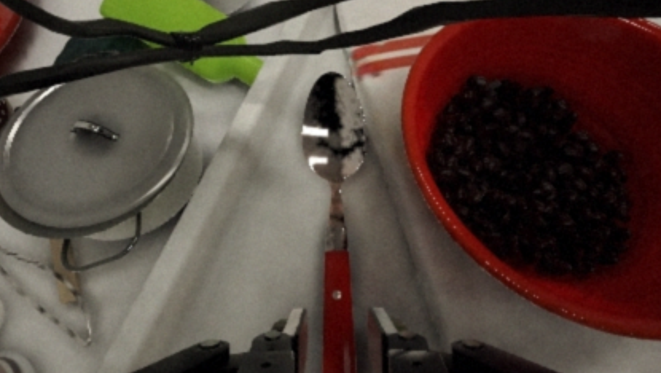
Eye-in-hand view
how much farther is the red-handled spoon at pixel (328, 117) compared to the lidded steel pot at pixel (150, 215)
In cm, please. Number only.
3
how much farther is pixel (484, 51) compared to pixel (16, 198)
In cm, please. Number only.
3
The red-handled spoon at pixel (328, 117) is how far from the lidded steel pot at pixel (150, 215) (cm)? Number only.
12
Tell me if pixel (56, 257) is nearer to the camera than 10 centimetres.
nope
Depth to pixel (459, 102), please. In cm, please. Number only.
18
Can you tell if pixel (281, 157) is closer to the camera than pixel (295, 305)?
nope
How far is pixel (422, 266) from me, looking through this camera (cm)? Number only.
16
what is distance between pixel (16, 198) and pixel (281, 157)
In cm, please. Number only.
13
